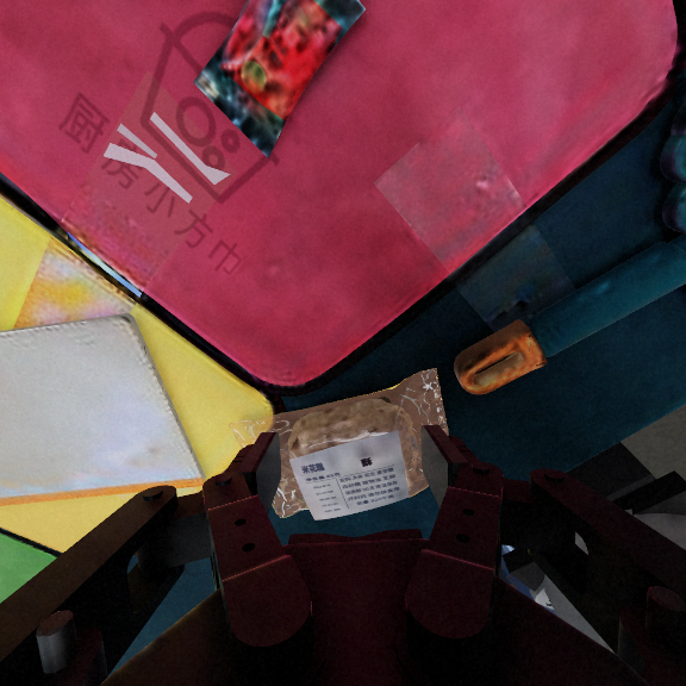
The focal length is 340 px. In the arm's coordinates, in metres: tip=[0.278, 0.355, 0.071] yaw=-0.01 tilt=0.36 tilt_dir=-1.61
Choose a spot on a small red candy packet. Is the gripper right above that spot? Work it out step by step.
Small red candy packet: at (250, 56)
Where the gripper would land: (346, 349)
Gap right in the image ≈ -0.035 m
Gap up in the image ≈ 0.151 m
Image right, in the arm's axes = (cos(yaw), sin(yaw)) = (cos(-0.01), sin(-0.01)) = (1.000, -0.010)
Image up, in the arm's axes = (-sin(yaw), cos(yaw)) = (0.010, 1.000)
Move = gap right × image right + gap up × image up = -0.035 × (1.000, -0.010) + 0.151 × (0.010, 1.000) = (-0.033, 0.151) m
New position = tip + move = (0.278, 0.355) + (-0.033, 0.151) = (0.245, 0.506) m
Length of the move = √((-0.033)² + 0.151²) = 0.155 m
Lined up (within 0.02 m)? 0.155 ≥ 0.02, so no
